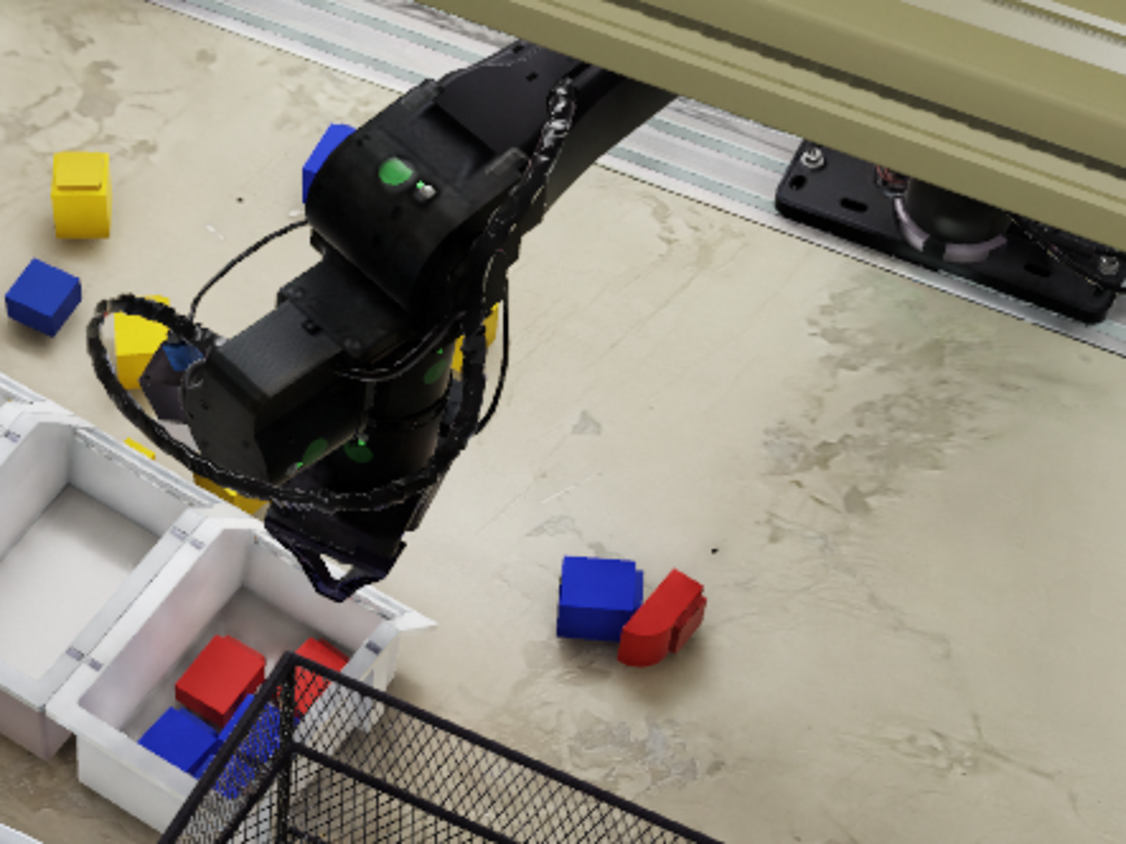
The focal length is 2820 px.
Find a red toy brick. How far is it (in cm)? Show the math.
Pixel: (667, 606)
Opposite edges: (628, 665), (698, 582)
Size in pixels = √((698 - 628)² + (665 - 582)²) = 109 px
True size ≈ 5.7 cm
Depth = focal length · true size / size in pixels = 2820 · 5.7 / 109 = 147.5 cm
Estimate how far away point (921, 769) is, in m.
1.47
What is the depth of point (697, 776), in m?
1.47
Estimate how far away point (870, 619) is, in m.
1.51
